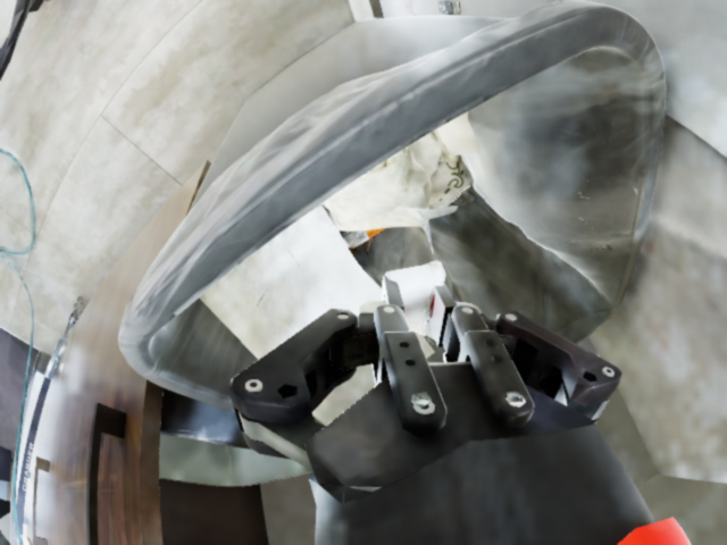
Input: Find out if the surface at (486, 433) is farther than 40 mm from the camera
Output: Yep.
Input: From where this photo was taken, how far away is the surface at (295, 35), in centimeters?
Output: 47.1 cm.
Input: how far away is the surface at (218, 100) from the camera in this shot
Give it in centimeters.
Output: 52.5 cm.
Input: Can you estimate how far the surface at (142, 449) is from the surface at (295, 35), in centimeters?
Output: 64.8 cm.
